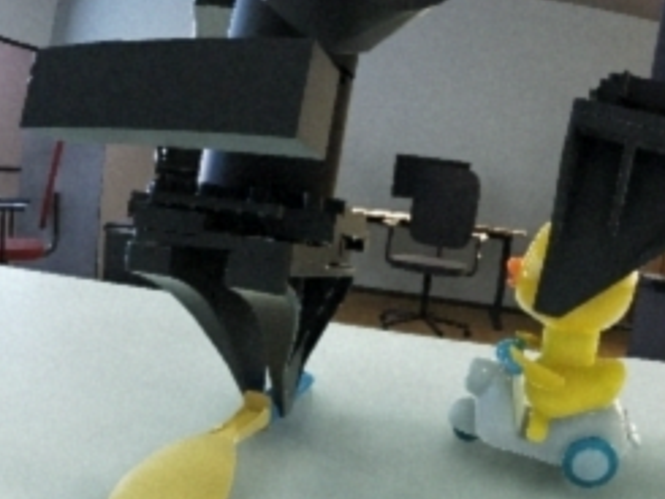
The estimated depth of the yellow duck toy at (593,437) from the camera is 21.3 cm.
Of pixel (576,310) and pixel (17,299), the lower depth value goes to pixel (576,310).
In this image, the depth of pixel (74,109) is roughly 14.7 cm.
